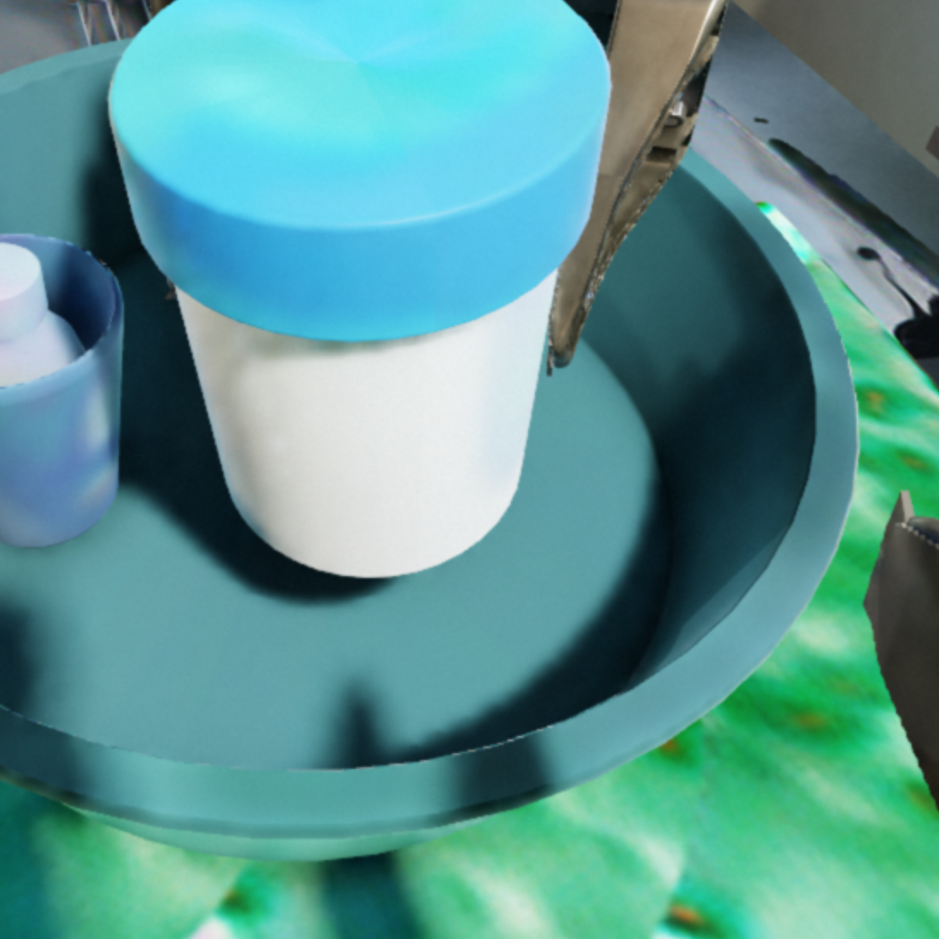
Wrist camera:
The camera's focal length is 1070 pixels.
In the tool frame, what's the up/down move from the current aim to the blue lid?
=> up: 17 millimeters
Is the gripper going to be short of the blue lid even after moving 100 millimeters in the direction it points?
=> nope
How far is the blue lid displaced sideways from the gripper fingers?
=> right: 7 millimeters
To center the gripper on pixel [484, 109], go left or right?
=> right
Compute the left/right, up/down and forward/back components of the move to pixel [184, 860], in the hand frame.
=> left: 39 millimeters / down: 138 millimeters / forward: 72 millimeters
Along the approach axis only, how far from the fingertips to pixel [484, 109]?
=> 87 millimeters
